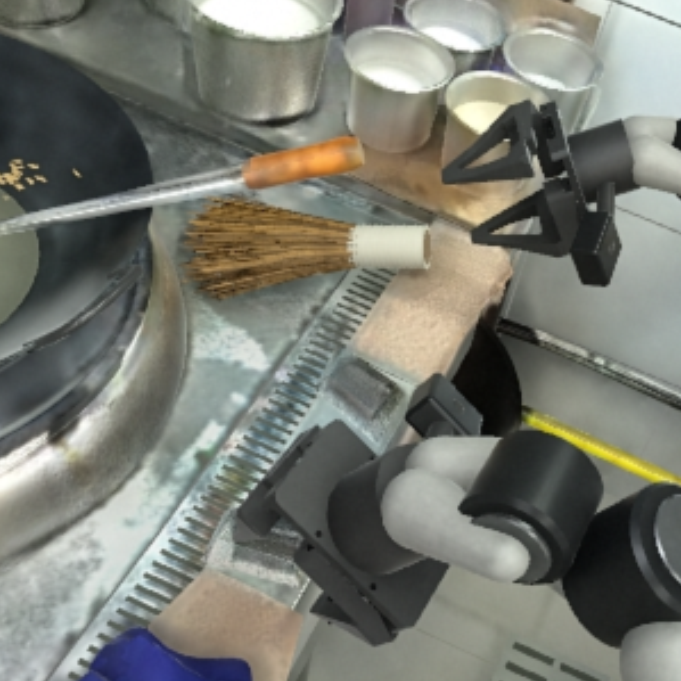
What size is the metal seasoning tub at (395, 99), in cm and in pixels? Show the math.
Actual span: about 14.5 cm
Edge pixels: (399, 27), (399, 152)
Span in the image = 152 - 27 = 125 px
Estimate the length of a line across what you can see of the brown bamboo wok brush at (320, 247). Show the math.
Actual span: about 24.2 cm
Edge pixels: (193, 247), (429, 247)
Span in the image = 429 - 193 = 236 px
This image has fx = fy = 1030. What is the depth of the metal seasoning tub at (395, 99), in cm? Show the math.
Distance = focal length * actual span / span in the image = 1030 * 14.5 / 125 = 119.5 cm
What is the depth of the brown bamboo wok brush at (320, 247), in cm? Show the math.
Distance = focal length * actual span / span in the image = 1030 * 24.2 / 236 = 105.6 cm
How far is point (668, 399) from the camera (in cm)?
168.7
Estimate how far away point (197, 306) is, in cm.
106.3
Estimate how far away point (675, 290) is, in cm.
156.9
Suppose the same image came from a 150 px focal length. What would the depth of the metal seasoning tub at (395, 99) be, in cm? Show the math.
Distance = focal length * actual span / span in the image = 150 * 14.5 / 125 = 17.4 cm
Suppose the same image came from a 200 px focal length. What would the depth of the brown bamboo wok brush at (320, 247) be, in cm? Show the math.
Distance = focal length * actual span / span in the image = 200 * 24.2 / 236 = 20.5 cm
